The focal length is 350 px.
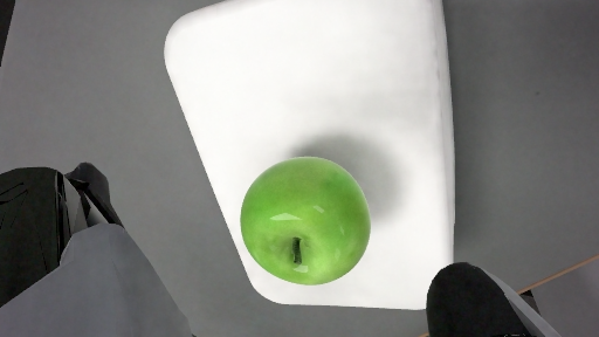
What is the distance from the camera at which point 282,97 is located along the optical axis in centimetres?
23.1

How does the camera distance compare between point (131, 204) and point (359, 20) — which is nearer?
point (359, 20)

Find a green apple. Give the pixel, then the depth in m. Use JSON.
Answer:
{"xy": [287, 214], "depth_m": 0.188}

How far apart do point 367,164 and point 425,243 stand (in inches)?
3.00

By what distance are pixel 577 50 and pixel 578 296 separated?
28.12 inches

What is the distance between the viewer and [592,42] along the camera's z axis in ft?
0.826

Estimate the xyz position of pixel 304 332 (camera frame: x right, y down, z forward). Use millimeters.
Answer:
(7, 231, 487)

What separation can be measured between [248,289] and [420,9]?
0.406m

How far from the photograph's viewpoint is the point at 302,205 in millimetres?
186

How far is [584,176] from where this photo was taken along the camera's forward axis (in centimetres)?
29.5

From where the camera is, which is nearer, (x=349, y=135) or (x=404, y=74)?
(x=404, y=74)

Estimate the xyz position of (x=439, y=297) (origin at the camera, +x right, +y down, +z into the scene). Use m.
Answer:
(0.041, 0.038, 0.102)

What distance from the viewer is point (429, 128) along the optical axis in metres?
0.215

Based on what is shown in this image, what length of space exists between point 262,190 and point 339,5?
0.374 feet

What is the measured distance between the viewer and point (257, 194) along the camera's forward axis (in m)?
0.199

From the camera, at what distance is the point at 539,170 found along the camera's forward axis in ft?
0.992

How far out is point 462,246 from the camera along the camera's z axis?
357mm
